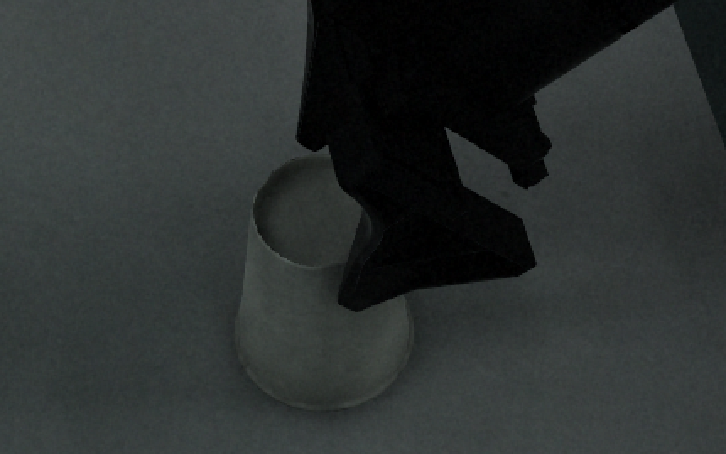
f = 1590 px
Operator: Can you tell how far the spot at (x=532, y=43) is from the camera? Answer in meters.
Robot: The spot at (x=532, y=43) has a depth from the camera of 0.512 metres.
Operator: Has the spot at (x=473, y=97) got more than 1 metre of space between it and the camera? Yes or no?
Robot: no
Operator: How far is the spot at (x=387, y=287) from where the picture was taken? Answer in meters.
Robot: The camera's distance to the spot at (x=387, y=287) comes out to 0.590 metres.
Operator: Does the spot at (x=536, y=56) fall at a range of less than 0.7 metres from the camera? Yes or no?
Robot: yes
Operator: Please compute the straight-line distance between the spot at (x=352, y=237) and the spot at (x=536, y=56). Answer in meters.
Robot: The distance of the spot at (x=352, y=237) from the spot at (x=536, y=56) is about 0.127 metres.
